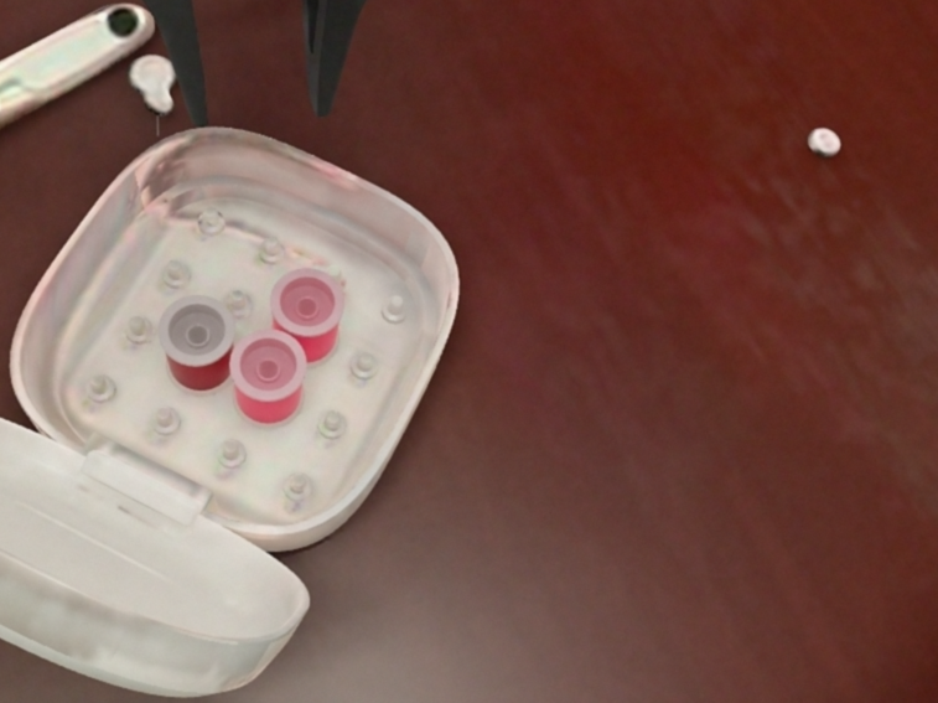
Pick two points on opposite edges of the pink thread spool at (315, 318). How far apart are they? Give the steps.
True span: about 2.0 cm
Endpoints: (272, 318), (340, 318)
Span in pixels = 340 - 272 = 68 px
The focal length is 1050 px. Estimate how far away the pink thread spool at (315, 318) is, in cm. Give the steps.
Depth = focal length * true span / span in pixels = 1050 * 2.0 / 68 = 30.9 cm
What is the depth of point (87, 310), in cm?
33.5
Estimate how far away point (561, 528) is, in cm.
33.0
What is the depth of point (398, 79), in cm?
39.1
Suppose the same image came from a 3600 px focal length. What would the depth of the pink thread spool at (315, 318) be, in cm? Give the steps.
Depth = focal length * true span / span in pixels = 3600 * 2.0 / 68 = 105.9 cm
